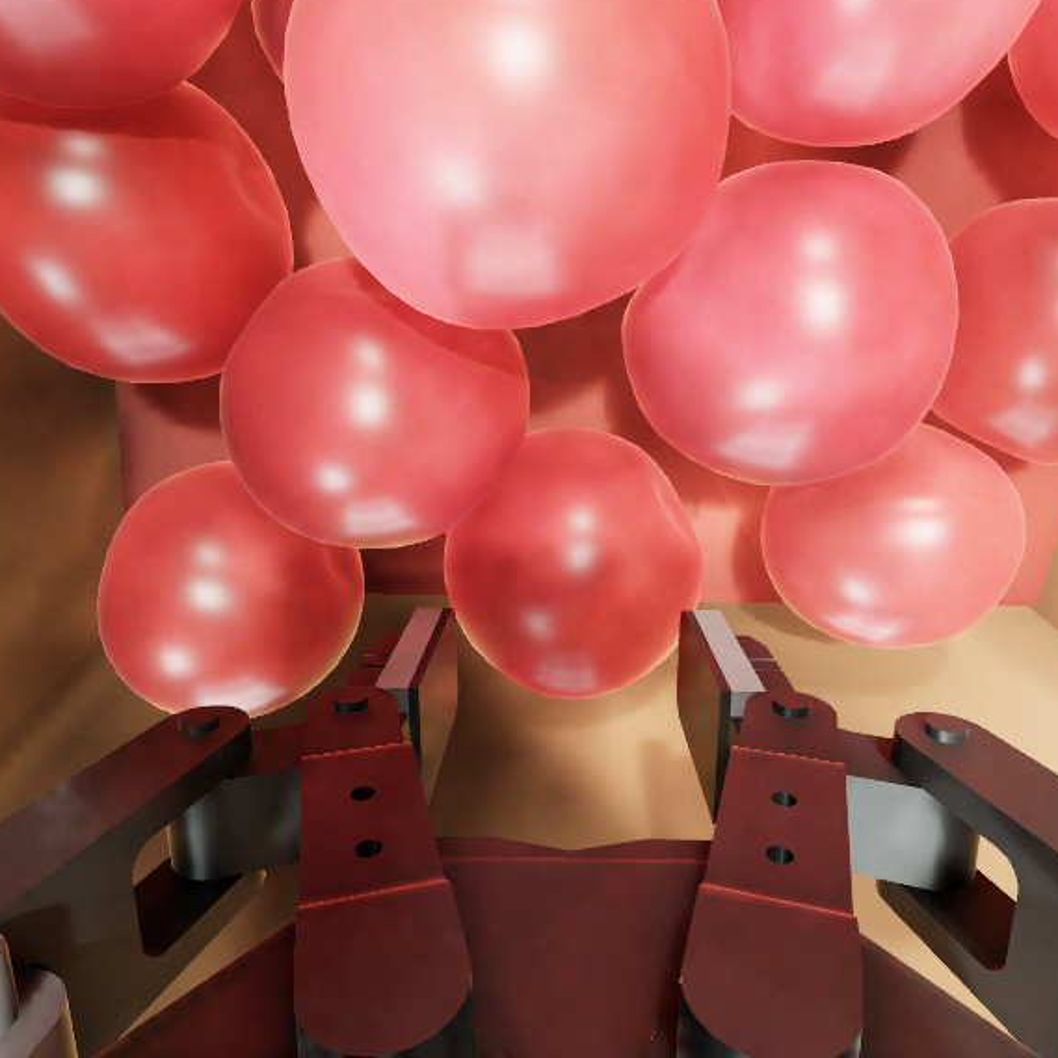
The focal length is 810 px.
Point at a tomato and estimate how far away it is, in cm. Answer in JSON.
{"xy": [597, 551], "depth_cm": 16.9}
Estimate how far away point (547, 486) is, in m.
0.175
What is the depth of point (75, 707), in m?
0.200
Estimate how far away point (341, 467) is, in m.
0.158
